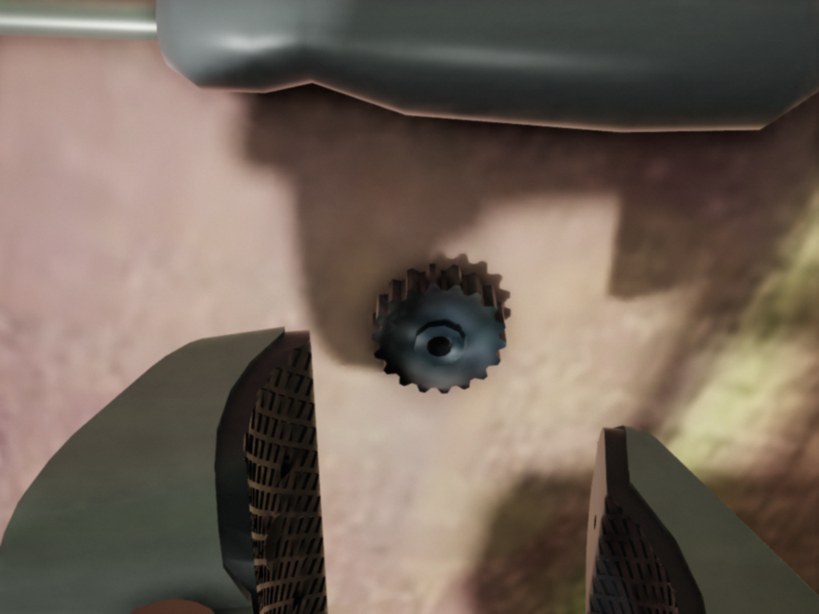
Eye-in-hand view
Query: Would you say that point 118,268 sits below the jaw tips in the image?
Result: no
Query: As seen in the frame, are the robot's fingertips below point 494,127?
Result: yes
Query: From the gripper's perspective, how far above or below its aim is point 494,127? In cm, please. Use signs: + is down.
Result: -3.4
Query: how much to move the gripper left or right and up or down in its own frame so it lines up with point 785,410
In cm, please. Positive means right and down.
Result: 6.0, 1.8
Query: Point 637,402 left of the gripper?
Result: no
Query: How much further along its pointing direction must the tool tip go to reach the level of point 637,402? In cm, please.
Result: 3.5
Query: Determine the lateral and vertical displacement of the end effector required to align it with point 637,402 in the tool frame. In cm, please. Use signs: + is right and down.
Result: 3.4, 1.7
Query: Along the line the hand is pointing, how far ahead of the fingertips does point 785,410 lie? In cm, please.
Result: 3.5
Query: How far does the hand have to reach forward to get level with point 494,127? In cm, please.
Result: 3.1
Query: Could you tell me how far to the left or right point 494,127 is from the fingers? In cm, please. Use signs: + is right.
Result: 0.6
